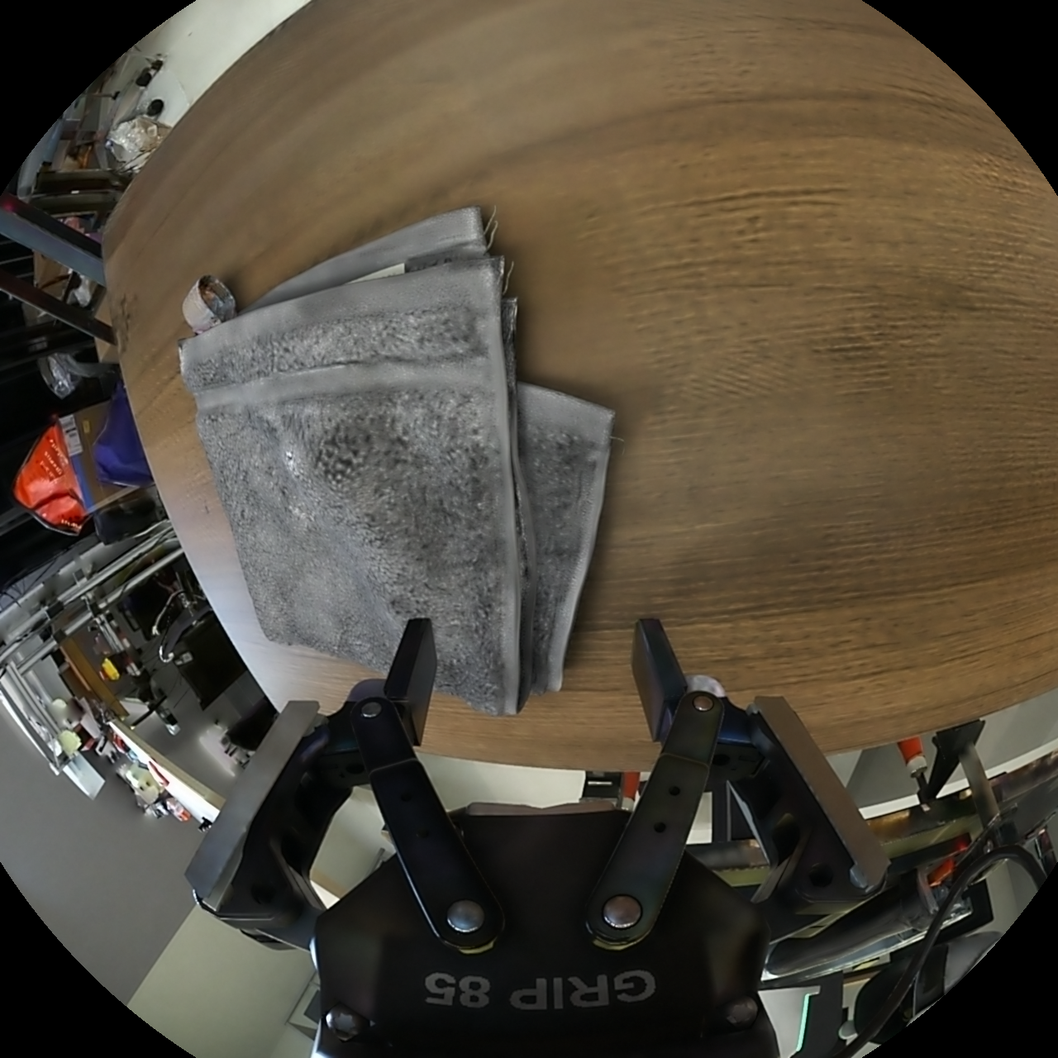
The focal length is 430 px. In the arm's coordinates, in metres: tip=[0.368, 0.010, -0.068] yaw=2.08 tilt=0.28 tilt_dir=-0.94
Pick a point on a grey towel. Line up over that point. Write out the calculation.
Grey towel: at (360, 384)
Where the gripper would land: (546, 608)
Gap right in the image ≈ -0.062 m
Gap up in the image ≈ 0.082 m
Image right, in the arm's axes = (cos(yaw), sin(yaw)) = (cos(2.08), sin(2.08)) = (-0.487, 0.873)
Image up, in the arm's axes = (-sin(yaw), cos(yaw)) = (-0.873, -0.487)
Move = gap right × image right + gap up × image up = -0.062 × (-0.487, 0.873) + 0.082 × (-0.873, -0.487) = (-0.041, -0.094) m
New position = tip + move = (0.368, 0.010) + (-0.041, -0.094) = (0.327, -0.084) m
Distance to move = √((-0.041)² + (-0.094)²) = 0.103 m
Lined up to begin with (within 0.02 m)? 0.103 ≥ 0.02, so no
